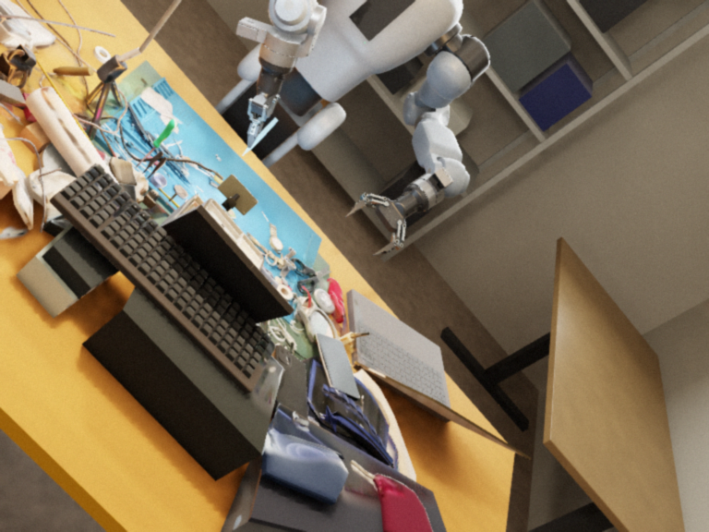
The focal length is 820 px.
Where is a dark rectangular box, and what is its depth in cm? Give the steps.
Position in the image: (181, 388)
Opposite edges: (128, 300), (264, 440)
Size in pixels = sqrt((264 - 128)^2 + (440 - 300)^2) = 195 px
Actual size ≈ 29.9 cm
Depth = focal length * actual size / size in pixels = 820 * 29.9 / 195 = 125.7 cm
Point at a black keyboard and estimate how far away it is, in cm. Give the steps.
Position in the image: (122, 235)
Opposite edges: (73, 181), (262, 371)
Size in pixels = sqrt((262 - 73)^2 + (371 - 181)^2) = 268 px
Actual size ≈ 41.8 cm
Depth = focal length * actual size / size in pixels = 820 * 41.8 / 268 = 127.9 cm
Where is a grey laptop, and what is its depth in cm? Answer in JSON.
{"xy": [408, 377], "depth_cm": 189.5}
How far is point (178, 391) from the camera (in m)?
1.230
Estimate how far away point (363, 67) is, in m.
1.868
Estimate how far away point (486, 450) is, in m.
2.032
